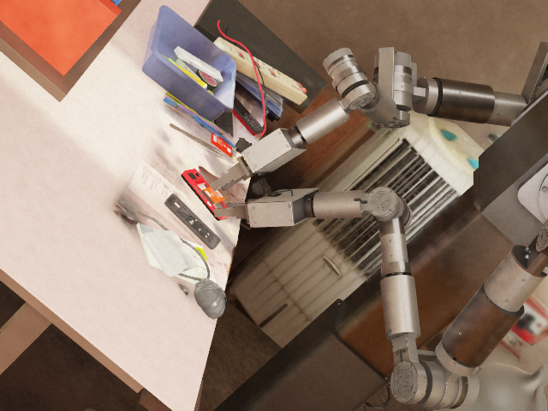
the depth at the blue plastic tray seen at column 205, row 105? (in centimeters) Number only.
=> 270
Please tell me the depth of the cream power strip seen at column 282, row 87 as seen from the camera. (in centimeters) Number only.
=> 304
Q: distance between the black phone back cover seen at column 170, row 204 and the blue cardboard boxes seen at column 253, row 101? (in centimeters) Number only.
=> 65
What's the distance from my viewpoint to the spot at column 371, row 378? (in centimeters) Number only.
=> 264
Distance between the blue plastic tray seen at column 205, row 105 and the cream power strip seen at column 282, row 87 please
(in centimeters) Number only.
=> 38
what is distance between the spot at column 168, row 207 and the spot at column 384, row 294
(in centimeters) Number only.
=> 41
